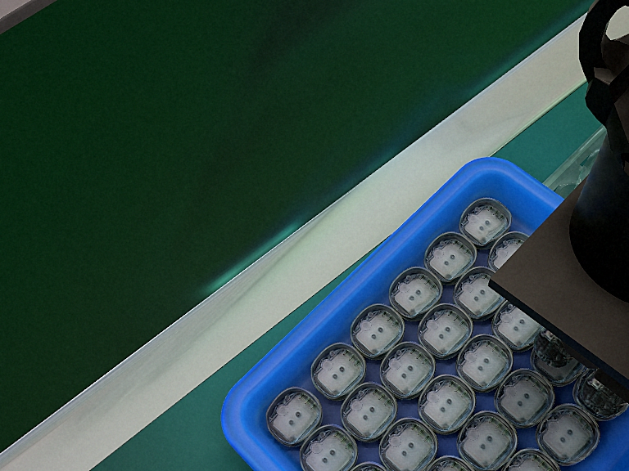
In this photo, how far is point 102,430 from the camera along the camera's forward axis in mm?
395

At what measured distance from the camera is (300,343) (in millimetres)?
353

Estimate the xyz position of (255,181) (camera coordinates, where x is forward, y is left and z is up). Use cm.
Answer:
(47.7, 4.0, 3.7)

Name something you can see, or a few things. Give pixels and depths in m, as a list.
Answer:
- housing (553, 437): 0.339 m

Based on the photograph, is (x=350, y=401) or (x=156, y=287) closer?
(x=350, y=401)

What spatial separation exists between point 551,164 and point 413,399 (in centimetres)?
18.9

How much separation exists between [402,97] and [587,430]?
0.261m

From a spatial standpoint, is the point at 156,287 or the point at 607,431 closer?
the point at 607,431

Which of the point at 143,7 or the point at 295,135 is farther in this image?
the point at 143,7

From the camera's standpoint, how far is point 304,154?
19.04 inches

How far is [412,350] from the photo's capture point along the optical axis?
1.193 feet

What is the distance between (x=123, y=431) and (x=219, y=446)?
0.057m

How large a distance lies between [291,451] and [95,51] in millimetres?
357

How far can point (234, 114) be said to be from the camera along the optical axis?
50.4 cm

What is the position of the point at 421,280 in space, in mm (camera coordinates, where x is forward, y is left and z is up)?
(381, -59, -25)

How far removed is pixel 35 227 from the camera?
1.561 feet

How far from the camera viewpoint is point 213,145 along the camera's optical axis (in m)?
0.493

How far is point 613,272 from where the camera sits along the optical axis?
0.228m
